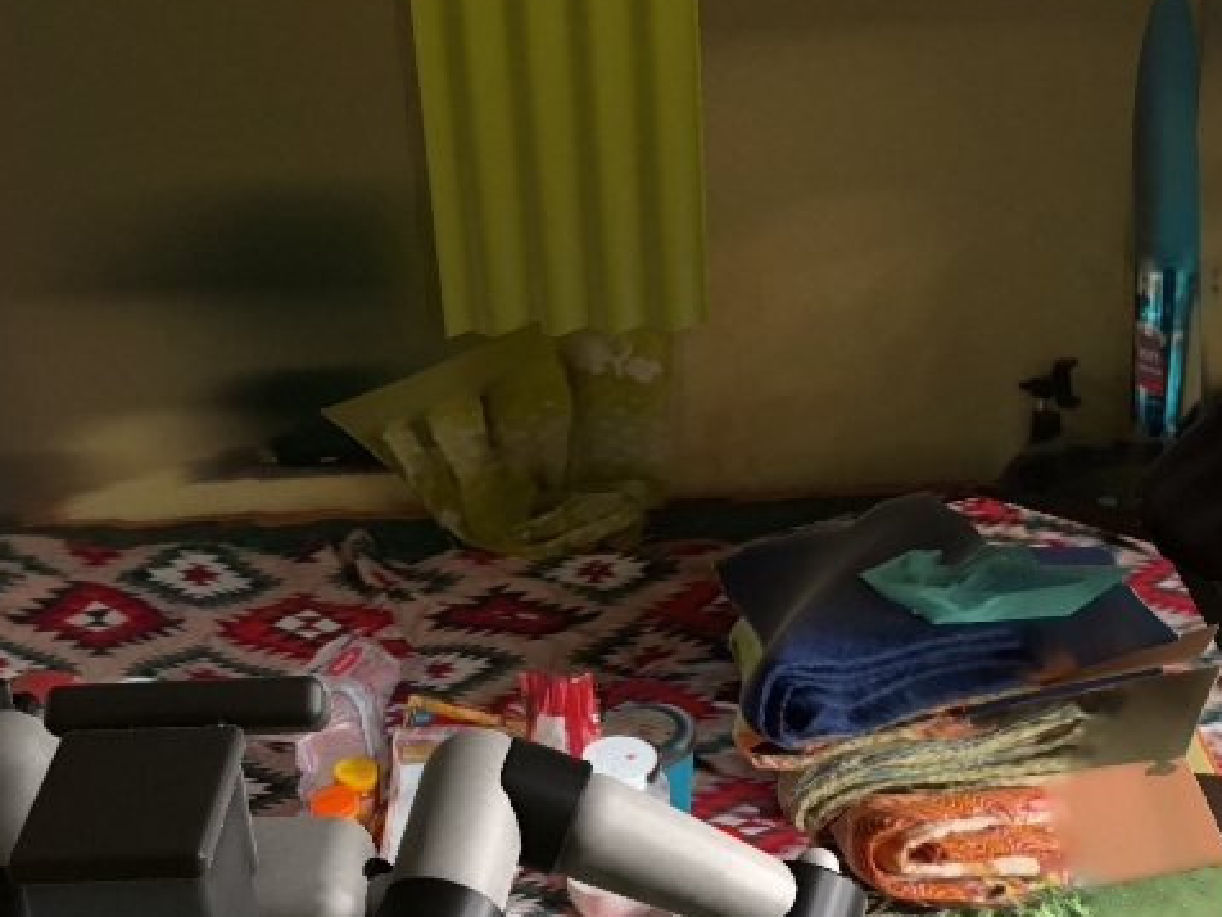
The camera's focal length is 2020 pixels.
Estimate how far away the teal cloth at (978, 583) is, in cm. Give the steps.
Actual size ≈ 26.7 cm
Edges: (875, 589), (1126, 575)
Size in the image = sqrt((1126 - 875)^2 + (589 - 575)^2) = 251 px
Distance from the camera = focal length * actual size / size in the image = 2020 * 26.7 / 251 = 214.9 cm
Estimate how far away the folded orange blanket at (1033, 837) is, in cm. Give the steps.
Actual size ≈ 36.6 cm
Edges: (844, 856), (1214, 820)
Size in the image = sqrt((1214 - 844)^2 + (856 - 820)^2) = 372 px
Distance from the camera = focal length * actual size / size in the image = 2020 * 36.6 / 372 = 198.7 cm
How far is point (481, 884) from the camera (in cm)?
136.7
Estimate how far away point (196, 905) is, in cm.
113.4
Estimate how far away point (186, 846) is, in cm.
111.8
